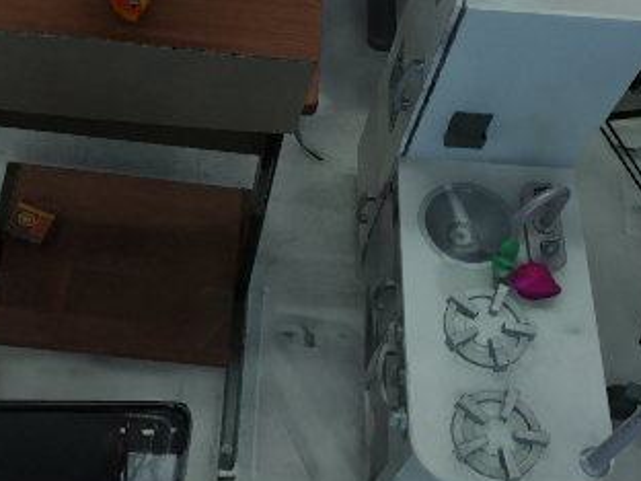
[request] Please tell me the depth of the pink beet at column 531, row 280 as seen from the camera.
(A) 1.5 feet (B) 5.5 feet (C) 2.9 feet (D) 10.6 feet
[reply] B
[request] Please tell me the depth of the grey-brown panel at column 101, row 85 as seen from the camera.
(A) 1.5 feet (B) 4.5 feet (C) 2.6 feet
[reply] B
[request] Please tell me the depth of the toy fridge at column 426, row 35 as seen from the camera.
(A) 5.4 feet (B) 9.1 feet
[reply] A
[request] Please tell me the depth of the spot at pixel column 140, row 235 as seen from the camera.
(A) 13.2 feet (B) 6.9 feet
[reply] B
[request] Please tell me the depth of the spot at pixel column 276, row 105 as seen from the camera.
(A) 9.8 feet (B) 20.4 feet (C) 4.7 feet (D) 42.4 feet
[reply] C
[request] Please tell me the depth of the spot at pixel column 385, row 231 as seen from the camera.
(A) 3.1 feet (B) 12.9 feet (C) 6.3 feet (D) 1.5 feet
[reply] C
